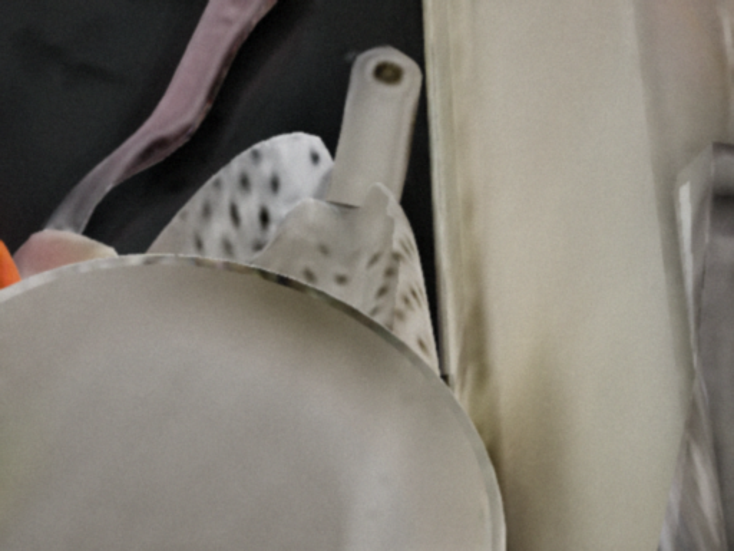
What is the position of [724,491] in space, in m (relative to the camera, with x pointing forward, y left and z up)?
(0.488, -0.060, -0.036)

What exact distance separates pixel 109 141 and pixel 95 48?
0.107 feet

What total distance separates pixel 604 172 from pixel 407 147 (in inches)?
6.57

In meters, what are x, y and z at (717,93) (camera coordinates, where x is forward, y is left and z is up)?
(0.559, -0.067, 0.035)

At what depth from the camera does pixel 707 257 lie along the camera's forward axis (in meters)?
0.52

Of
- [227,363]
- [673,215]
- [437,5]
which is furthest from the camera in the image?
[437,5]

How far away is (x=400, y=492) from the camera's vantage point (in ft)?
1.86

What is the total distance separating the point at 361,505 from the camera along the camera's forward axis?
0.58 metres

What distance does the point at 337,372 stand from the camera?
561 mm

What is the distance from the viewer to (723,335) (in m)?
0.51

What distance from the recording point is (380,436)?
22.19 inches

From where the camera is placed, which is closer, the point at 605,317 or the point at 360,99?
the point at 605,317

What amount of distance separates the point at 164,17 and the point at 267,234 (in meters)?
0.09

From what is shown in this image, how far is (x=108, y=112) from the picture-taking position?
744 mm

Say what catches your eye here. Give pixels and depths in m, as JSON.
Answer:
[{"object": "pink utensil", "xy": [198, 95], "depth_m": 0.737}]

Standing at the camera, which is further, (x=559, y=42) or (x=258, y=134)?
(x=258, y=134)

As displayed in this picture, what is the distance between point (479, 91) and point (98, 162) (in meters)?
0.14

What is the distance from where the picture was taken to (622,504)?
51.3cm
